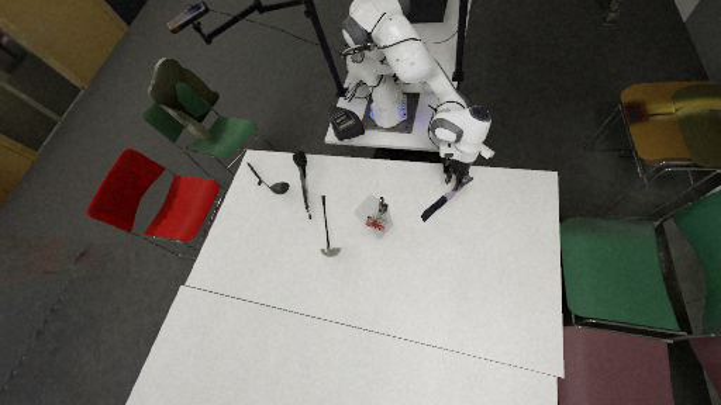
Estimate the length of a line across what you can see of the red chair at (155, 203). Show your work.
Physical size ~ 48.1 cm
Edge pixels: (141, 237), (170, 170)
Apparent size = sqrt((170 - 141)**2 + (237 - 170)**2) = 73 px
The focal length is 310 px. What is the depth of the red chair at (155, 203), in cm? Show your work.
Depth = focal length * physical size / apparent size = 310 * 48.1 / 73 = 204.3 cm
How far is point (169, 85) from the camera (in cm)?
200.6
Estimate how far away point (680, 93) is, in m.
1.443
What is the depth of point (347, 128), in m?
1.493
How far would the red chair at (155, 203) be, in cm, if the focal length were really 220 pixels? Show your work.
Depth = focal length * physical size / apparent size = 220 * 48.1 / 73 = 145.0 cm
